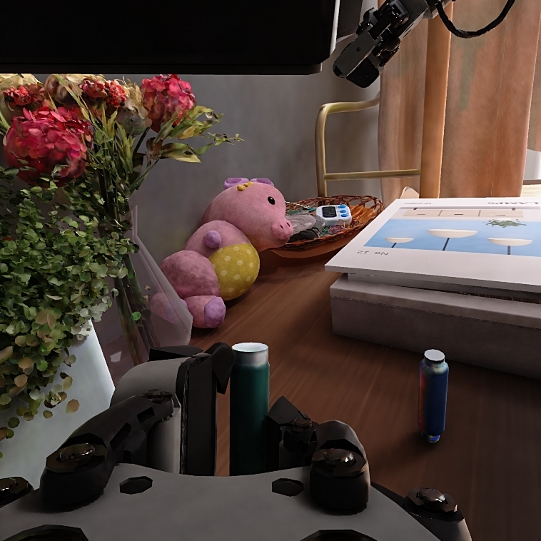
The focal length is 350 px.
### If I'm looking through this camera, how far away is the blue spool located at <432, 365>?
Approximately 19.6 centimetres

### When you look at this picture and think about how far things are from the camera, which would you say is nearer, the green potted plant located at <32, 423> or the furniture catalogue located at <410, 242>?
The green potted plant

### Give me the depth of the pink plush toy located at <207, 260>.
Approximately 38.6 centimetres

### In the actual world, the furniture catalogue located at <410, 242> is how far from the pink plush toy located at <207, 260>?
Approximately 21.8 centimetres

### the depth at the surface at <451, 298>?
Approximately 27.6 centimetres

### Give the range difference of the surface at <365, 418> relative to the surface at <9, 153>.
Approximately 3.9 centimetres

### camera distance: the surface at <316, 290> less than the surface at <340, 361>?
No

### need distance the blue spool located at <432, 365> to the surface at <365, 418>
Approximately 7.1 centimetres

